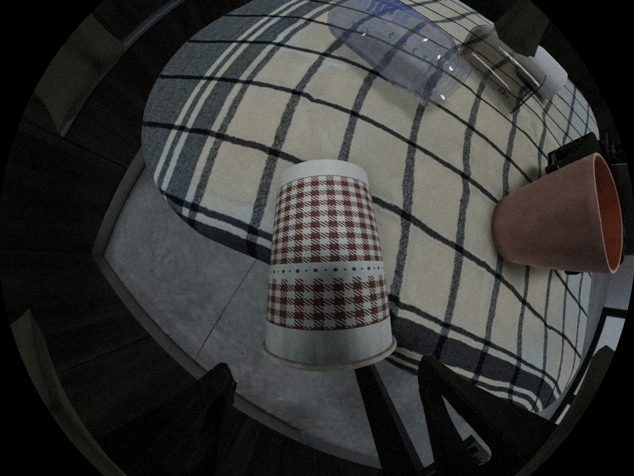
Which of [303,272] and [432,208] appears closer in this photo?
[303,272]

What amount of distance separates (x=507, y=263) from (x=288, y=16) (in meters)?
0.357

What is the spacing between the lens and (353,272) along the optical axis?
0.089m

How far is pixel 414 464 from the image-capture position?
0.508 feet

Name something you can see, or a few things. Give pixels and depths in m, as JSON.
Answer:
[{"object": "checkered paper cup", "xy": [315, 240], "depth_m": 0.091}, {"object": "pink cup", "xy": [557, 224], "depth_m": 0.072}, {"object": "clear blue plastic bottle", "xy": [419, 54], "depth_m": 0.101}]

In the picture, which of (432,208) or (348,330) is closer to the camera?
(348,330)

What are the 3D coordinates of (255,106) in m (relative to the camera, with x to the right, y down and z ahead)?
(-0.052, -0.111, 0.158)

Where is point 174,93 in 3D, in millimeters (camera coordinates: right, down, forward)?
(-152, -153, 163)

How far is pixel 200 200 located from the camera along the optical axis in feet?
0.502

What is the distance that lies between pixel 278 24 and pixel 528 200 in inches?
11.90

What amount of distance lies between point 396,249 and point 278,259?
87 millimetres

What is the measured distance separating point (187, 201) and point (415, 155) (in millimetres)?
184

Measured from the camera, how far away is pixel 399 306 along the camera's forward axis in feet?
0.472

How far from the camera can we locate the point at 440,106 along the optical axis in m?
0.158

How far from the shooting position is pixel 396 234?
14.6cm

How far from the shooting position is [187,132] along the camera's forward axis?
15.9cm

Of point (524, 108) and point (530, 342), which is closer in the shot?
point (530, 342)

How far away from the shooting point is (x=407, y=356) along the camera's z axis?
0.142m
